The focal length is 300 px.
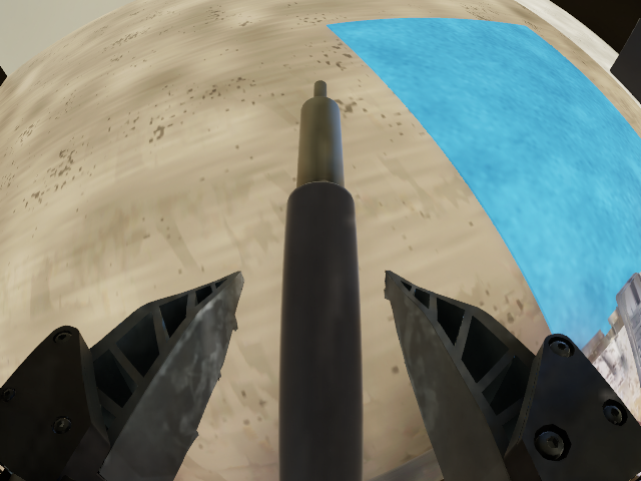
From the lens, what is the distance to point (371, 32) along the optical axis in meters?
0.229

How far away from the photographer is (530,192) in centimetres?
15.0

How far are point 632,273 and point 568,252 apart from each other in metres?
0.072

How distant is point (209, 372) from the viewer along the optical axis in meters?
0.069

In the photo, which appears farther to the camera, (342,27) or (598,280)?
(342,27)

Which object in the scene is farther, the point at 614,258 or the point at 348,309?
the point at 614,258

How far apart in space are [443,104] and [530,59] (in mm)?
185

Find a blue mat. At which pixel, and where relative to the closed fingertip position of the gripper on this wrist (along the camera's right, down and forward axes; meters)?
[580,207], offset (0.176, -0.040, 0.039)

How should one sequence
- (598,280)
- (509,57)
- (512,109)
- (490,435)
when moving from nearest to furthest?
(490,435), (598,280), (512,109), (509,57)

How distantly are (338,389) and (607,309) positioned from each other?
0.168 metres

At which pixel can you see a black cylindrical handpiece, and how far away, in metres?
[329,419], 0.081 metres

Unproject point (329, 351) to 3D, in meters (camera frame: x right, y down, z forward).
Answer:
(0.003, 0.035, 0.090)

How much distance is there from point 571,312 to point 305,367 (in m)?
0.143

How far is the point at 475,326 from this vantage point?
0.204ft

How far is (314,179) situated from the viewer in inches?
4.87

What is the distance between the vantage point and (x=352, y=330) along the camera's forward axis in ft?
0.319

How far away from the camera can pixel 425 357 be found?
63 millimetres

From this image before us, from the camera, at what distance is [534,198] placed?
149 mm

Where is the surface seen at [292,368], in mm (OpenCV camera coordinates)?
(-9, 41, 91)
